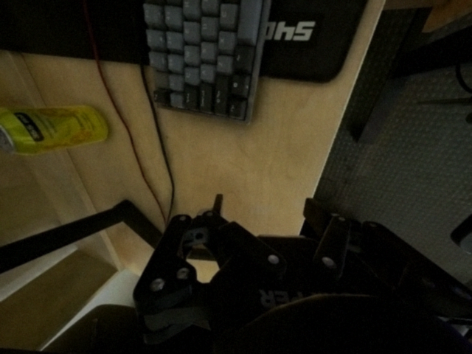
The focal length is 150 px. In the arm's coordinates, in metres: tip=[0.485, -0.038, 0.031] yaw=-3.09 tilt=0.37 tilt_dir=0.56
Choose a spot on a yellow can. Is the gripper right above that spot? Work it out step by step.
Yellow can: pixel (51, 134)
Where the gripper would land: (270, 173)
Offset right in the image ≈ -0.319 m
Offset up in the image ≈ 0.040 m
Image right, in the arm's axes = (cos(yaw), sin(yaw)) = (cos(-3.09), sin(-3.09)) = (-0.999, -0.052)
Image up, in the arm's axes = (-sin(yaw), cos(yaw)) = (0.052, -0.999)
Move = offset right × image right + offset up × image up = -0.319 × (-0.999, -0.052) + 0.040 × (0.052, -0.999) = (0.321, -0.023) m
New position = tip + move = (0.485, -0.038) + (0.321, -0.023) = (0.806, -0.061) m
Distance to move = √(0.321² + (-0.023)²) = 0.322 m
Lined up (within 0.02 m)? 0.322 ≥ 0.02, so no
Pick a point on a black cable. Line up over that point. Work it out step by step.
Black cable: pixel (147, 89)
Where the gripper would land: (270, 173)
Offset right in the image ≈ -0.204 m
Offset up in the image ≈ 0.105 m
Image right, in the arm's axes = (cos(yaw), sin(yaw)) = (cos(-3.09), sin(-3.09)) = (-0.999, -0.052)
Image up, in the arm's axes = (-sin(yaw), cos(yaw)) = (0.052, -0.999)
Move = offset right × image right + offset up × image up = -0.204 × (-0.999, -0.052) + 0.105 × (0.052, -0.999) = (0.209, -0.094) m
New position = tip + move = (0.485, -0.038) + (0.209, -0.094) = (0.694, -0.132) m
Distance to move = √(0.209² + (-0.094)²) = 0.229 m
Lined up already (within 0.02 m)? 0.229 ≥ 0.02, so no
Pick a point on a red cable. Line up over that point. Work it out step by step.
Red cable: pixel (112, 100)
Where the gripper would land: (270, 173)
Offset right in the image ≈ -0.283 m
Offset up in the image ≈ 0.086 m
Image right, in the arm's axes = (cos(yaw), sin(yaw)) = (cos(-3.09), sin(-3.09)) = (-0.999, -0.052)
Image up, in the arm's axes = (-sin(yaw), cos(yaw)) = (0.052, -0.999)
Move = offset right × image right + offset up × image up = -0.283 × (-0.999, -0.052) + 0.086 × (0.052, -0.999) = (0.287, -0.071) m
New position = tip + move = (0.485, -0.038) + (0.287, -0.071) = (0.772, -0.109) m
Distance to move = √(0.287² + (-0.071)²) = 0.296 m
Lined up already (within 0.02 m)? 0.296 ≥ 0.02, so no
